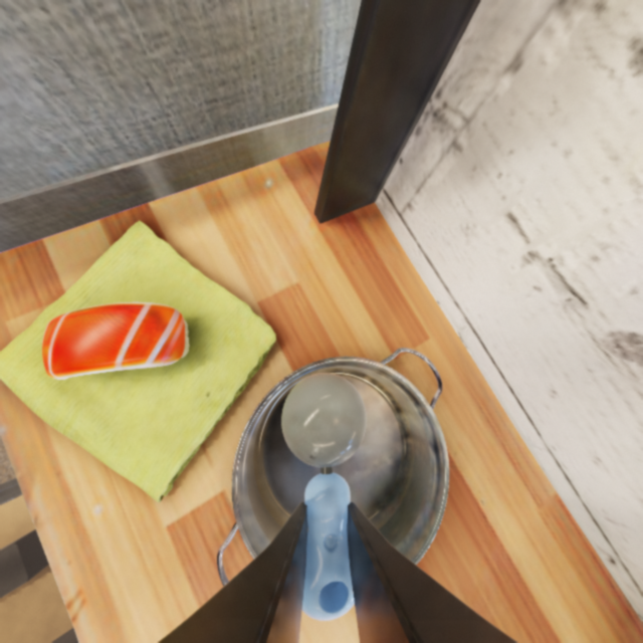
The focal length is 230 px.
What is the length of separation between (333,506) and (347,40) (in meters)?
0.265

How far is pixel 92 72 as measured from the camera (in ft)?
0.364

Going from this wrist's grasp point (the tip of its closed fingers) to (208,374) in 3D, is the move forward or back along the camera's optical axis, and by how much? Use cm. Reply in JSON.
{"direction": "forward", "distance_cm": 3.2}

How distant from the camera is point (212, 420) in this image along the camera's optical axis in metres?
0.117

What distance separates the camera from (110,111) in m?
0.125

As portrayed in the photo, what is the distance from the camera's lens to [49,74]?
10.5 centimetres

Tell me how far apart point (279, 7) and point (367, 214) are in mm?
116

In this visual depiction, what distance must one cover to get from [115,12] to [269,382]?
18.2 cm

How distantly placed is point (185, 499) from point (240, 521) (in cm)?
4.4

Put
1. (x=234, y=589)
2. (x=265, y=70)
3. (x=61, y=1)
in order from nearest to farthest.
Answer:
(x=234, y=589) < (x=61, y=1) < (x=265, y=70)

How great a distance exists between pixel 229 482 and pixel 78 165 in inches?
7.97

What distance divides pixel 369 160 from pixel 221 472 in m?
0.181

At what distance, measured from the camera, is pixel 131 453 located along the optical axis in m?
0.110

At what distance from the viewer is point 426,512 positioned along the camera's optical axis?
107mm

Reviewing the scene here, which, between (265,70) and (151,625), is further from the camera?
(265,70)

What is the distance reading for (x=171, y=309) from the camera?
0.106m

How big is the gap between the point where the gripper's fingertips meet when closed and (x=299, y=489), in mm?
39

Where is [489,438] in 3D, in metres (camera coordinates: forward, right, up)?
(0.143, 0.104, -0.072)

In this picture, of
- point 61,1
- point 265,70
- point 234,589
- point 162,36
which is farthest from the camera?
point 265,70

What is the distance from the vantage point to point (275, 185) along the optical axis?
158 mm

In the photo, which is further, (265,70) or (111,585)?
(265,70)

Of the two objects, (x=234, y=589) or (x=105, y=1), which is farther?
(x=105, y=1)

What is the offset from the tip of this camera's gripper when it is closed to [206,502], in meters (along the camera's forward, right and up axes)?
(0.028, -0.060, -0.018)

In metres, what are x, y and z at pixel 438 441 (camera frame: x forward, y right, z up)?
(0.111, 0.056, -0.058)

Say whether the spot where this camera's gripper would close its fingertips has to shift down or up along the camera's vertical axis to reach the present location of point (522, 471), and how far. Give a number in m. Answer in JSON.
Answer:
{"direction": "down", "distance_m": 0.018}

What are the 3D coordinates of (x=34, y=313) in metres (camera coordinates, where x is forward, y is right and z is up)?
(0.124, -0.154, 0.004)

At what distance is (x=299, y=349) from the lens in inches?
5.45
